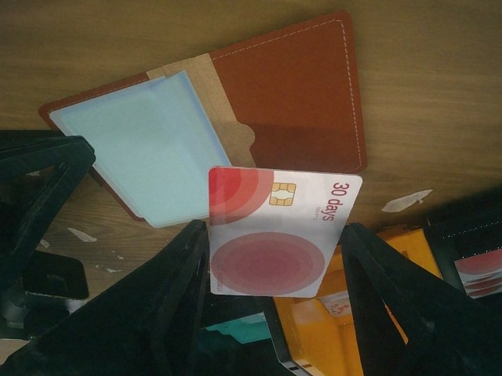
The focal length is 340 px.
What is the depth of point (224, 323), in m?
0.347
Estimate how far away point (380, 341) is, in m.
0.114
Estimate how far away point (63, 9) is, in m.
0.152
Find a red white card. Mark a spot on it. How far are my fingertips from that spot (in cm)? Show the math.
Where the fingertips would meet: at (275, 231), depth ≈ 13.8 cm
Red white card: at (264, 251), depth ≈ 14.6 cm
Ahead = object depth - fingertip depth = 14.6 - 13.8 = 0.8 cm
Right of the fingertips ≈ -0.5 cm
Down from the fingertips ≈ 1.0 cm
Distance = sqrt(ahead^2 + right^2 + down^2) = sqrt(0.8^2 + (-0.5)^2 + 1.0^2) = 1.4 cm
